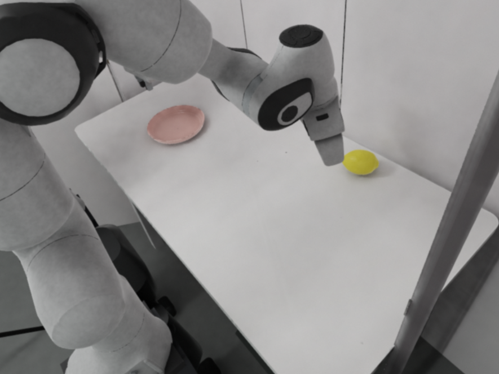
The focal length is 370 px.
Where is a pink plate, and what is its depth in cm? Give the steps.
Pixel: (179, 125)
Opposite edges: (147, 131), (204, 117)
Size in the image = √((204 − 147)² + (131 − 117)²) = 59 px
Actual size ≈ 19.6 cm
Depth = focal length × actual size ÷ size in the image = 370 × 19.6 ÷ 59 = 122.9 cm
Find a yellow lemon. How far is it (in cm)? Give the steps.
Pixel: (366, 163)
Opposite edges: (360, 149), (360, 174)
Size in the image = 174 − 149 = 25 px
Actual size ≈ 6.5 cm
Depth = focal length × actual size ÷ size in the image = 370 × 6.5 ÷ 25 = 96.2 cm
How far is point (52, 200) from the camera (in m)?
0.432
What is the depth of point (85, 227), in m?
0.550
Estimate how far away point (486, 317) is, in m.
1.030
